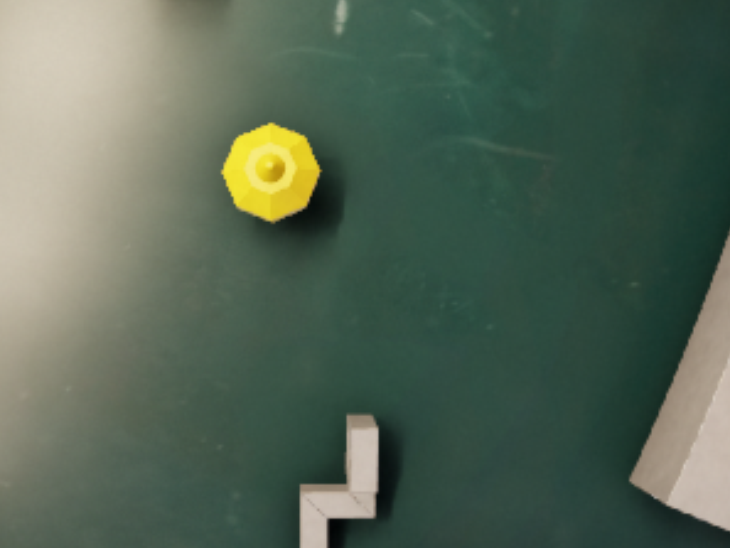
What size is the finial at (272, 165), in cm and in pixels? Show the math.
Physical size ≈ 2.6 cm
Edge pixels: (253, 216), (287, 130)
Apparent size = √((287 − 253)² + (216 − 130)²) = 92 px
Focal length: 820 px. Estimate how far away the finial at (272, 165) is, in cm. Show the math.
Depth = focal length × physical size / apparent size = 820 × 2.6 / 92 = 23.2 cm
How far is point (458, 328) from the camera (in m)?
0.248
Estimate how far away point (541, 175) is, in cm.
24.5
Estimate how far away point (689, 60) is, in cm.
24.4
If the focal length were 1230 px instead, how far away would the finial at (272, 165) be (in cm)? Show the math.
Depth = focal length × physical size / apparent size = 1230 × 2.6 / 92 = 34.8 cm
